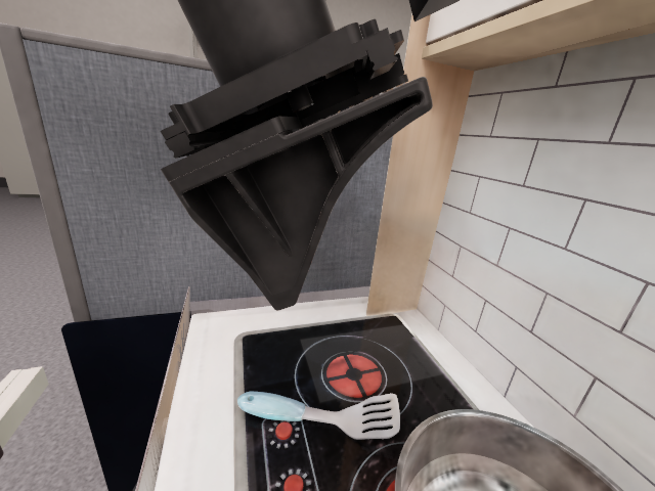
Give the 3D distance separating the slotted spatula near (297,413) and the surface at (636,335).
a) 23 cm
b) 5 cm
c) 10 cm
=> a
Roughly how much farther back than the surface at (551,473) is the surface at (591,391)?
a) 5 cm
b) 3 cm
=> b
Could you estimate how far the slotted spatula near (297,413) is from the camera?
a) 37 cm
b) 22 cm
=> b
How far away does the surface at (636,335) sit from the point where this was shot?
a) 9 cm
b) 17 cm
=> b
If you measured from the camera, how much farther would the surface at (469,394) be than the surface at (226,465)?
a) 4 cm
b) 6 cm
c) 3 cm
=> b
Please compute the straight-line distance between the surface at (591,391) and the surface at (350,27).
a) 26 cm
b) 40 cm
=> a
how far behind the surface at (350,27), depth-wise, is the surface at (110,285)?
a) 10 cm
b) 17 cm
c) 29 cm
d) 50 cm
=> c
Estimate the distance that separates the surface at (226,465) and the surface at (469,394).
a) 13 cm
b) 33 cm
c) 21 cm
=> c
